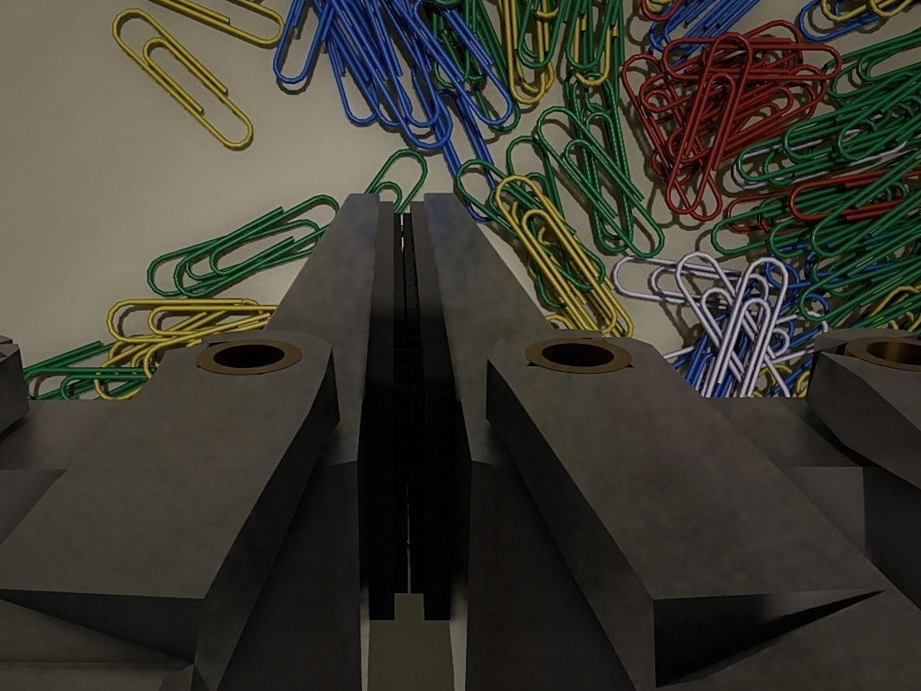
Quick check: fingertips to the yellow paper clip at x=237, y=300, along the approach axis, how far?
About 0.022 m

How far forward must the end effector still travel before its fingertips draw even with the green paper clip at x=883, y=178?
About 0.025 m

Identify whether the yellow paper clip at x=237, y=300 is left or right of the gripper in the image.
Left

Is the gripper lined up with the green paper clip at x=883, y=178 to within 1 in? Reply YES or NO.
NO

